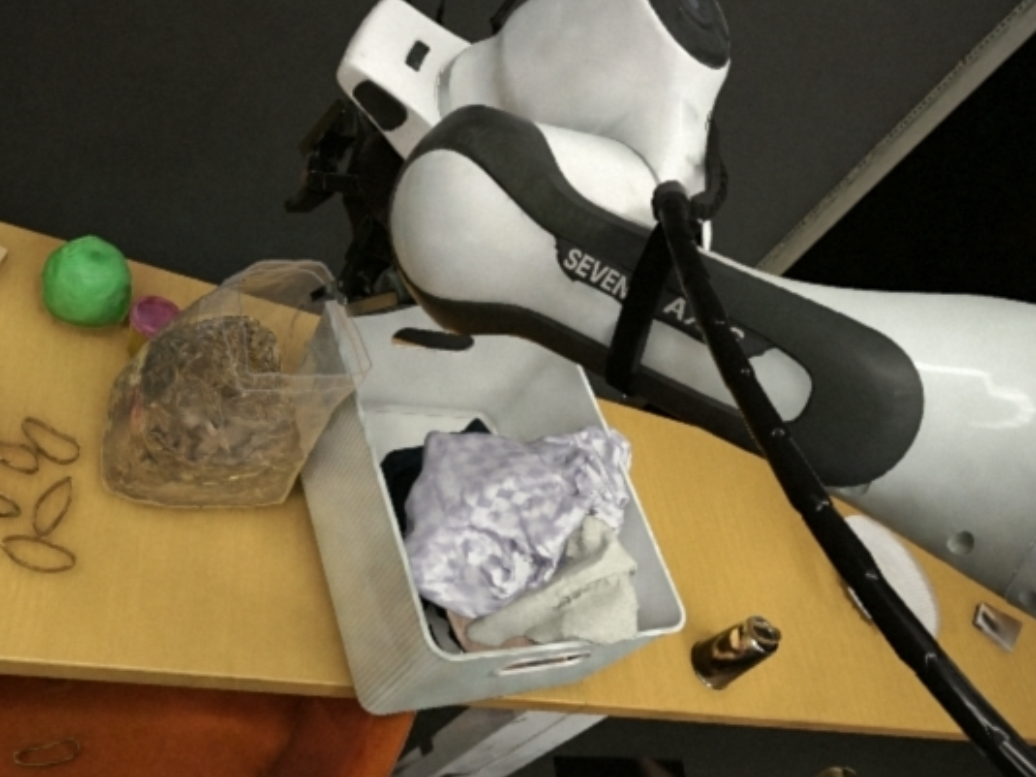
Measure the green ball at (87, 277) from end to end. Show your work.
True span ≈ 8.4 cm
Opposite edges: (87, 236), (87, 329)
Span in pixels = 329 - 236 = 93 px
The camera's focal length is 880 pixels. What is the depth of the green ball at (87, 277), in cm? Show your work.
Depth = focal length · true span / span in pixels = 880 · 8.4 / 93 = 79.5 cm
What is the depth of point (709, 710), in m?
1.032
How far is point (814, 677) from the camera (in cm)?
116.8
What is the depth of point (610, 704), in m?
0.957
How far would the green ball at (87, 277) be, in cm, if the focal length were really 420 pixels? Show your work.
Depth = focal length · true span / span in pixels = 420 · 8.4 / 93 = 37.9 cm
